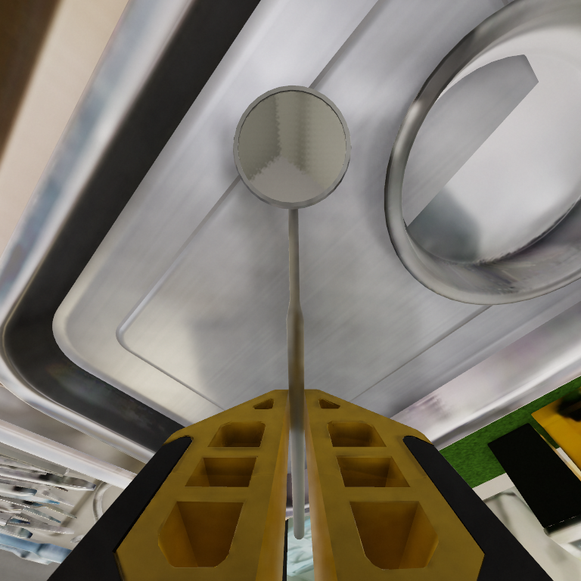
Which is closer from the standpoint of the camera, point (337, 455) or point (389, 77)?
point (337, 455)

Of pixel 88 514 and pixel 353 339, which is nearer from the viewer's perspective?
pixel 353 339

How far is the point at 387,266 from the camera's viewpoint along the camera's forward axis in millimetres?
106

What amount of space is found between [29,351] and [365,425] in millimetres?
138

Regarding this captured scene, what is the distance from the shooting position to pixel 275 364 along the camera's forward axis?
12.8 cm

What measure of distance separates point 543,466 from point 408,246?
1561 millimetres

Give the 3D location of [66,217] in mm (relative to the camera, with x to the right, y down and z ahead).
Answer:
(-70, -23, 84)

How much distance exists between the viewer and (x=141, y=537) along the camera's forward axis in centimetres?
3.7

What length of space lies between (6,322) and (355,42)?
152mm

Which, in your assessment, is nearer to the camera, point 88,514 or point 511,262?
point 511,262

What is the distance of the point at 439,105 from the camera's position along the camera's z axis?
83mm

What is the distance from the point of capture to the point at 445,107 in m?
0.084

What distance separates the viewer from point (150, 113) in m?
0.076

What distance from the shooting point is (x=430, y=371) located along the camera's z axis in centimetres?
13.1

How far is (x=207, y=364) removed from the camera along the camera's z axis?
129 millimetres

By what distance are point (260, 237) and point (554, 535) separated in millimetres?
1539

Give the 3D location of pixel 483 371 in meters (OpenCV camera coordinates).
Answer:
(0.089, 0.037, 0.125)
